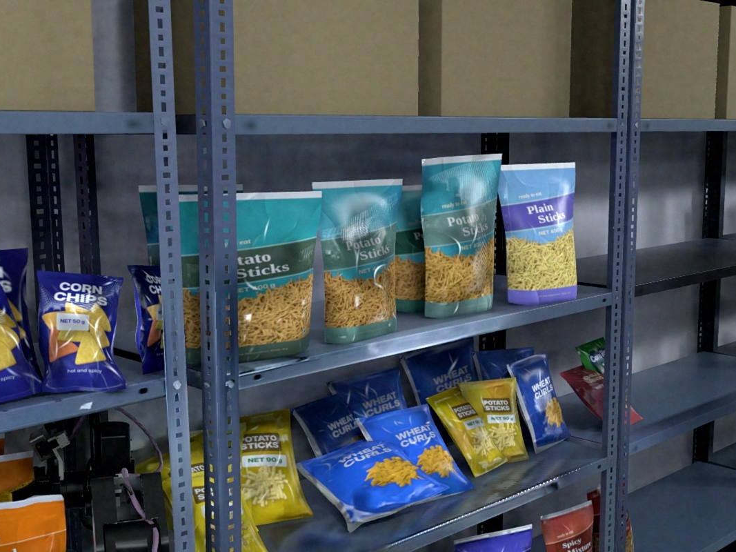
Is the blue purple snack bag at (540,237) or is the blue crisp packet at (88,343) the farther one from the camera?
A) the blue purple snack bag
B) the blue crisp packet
A) the blue purple snack bag

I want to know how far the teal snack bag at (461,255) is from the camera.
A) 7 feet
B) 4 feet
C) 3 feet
A) 7 feet

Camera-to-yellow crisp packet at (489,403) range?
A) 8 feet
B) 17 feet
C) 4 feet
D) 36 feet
A) 8 feet

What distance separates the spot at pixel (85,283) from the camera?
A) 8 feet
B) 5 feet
B) 5 feet

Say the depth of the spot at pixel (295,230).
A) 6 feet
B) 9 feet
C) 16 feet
A) 6 feet

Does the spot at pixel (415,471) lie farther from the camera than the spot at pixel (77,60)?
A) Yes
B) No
A) Yes

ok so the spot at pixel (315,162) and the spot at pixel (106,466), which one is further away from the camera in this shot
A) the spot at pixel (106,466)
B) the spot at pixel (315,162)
B) the spot at pixel (315,162)

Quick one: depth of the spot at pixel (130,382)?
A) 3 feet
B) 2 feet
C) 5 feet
C) 5 feet

